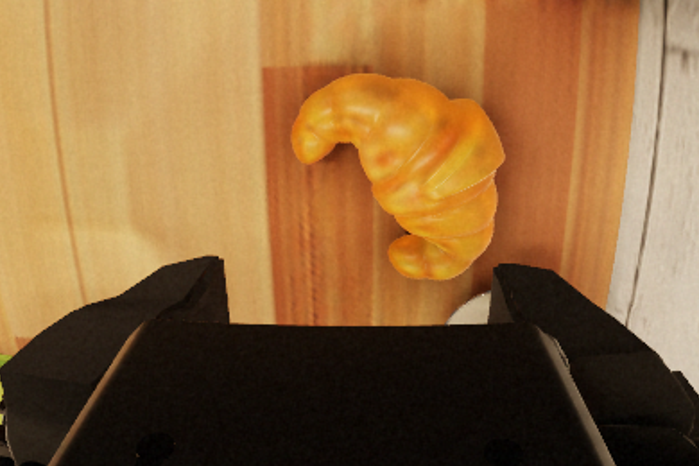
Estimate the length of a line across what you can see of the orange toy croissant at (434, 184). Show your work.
True span ≈ 5.8 cm
Edges: (340, 77), (488, 245)
Span in the image = sqrt((488 - 340)^2 + (245 - 77)^2) = 224 px
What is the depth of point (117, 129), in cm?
15.1
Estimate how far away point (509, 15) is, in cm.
15.3
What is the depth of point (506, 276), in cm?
9.7
